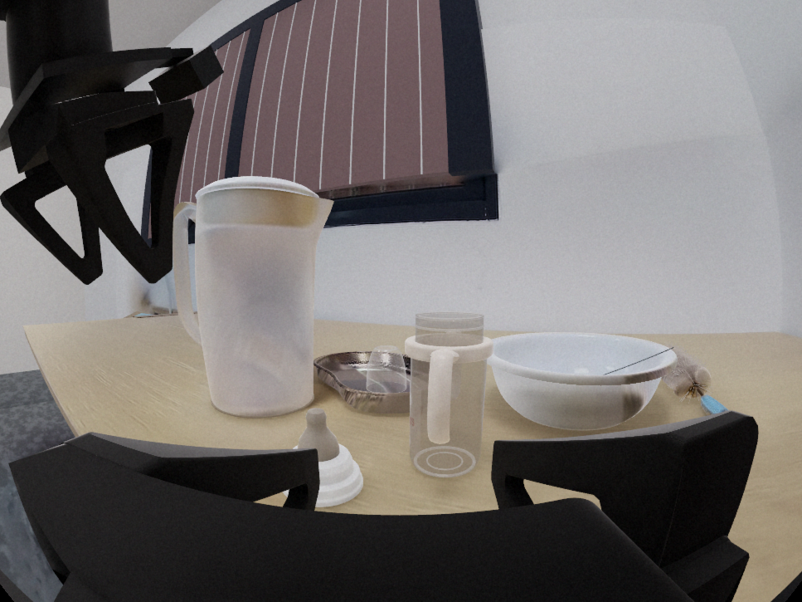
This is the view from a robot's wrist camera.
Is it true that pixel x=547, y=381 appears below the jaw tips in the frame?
no
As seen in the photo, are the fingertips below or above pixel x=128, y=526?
above
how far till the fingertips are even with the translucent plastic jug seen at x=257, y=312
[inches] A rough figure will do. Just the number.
7
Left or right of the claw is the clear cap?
left
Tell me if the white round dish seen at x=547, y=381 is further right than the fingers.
yes
